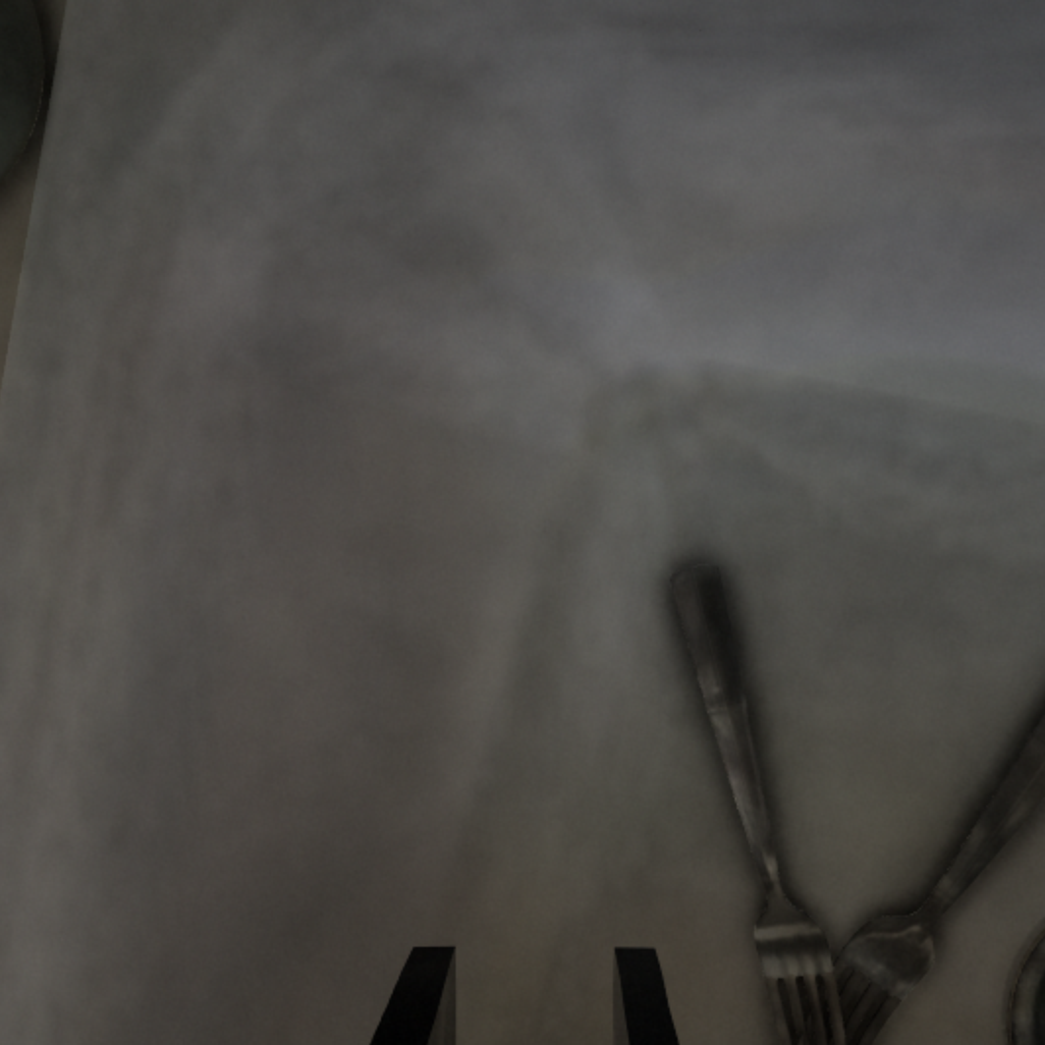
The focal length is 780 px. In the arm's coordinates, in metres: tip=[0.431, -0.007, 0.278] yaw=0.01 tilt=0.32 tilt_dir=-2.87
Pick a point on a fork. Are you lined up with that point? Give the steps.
Fork: pixel (788, 935)
Where the gripper would land: (693, 720)
Offset right in the picture ≈ 0.036 m
Offset up in the picture ≈ -0.079 m
Picture right, in the arm's axes = (cos(yaw), sin(yaw)) = (cos(0.01), sin(0.01)) = (1.000, 0.010)
Picture up, in the arm's axes = (-sin(yaw), cos(yaw)) = (-0.010, 1.000)
Move = offset right × picture right + offset up × picture up = 0.036 × (1.000, 0.010) + (-0.079) × (-0.010, 1.000) = (0.037, -0.079) m
Target = tip + move = (0.431, -0.007) + (0.037, -0.079) = (0.468, -0.086) m
Length of the move = √(0.037² + (-0.079)²) = 0.087 m
Lined up (within 0.02 m)? 0.087 ≥ 0.02, so no
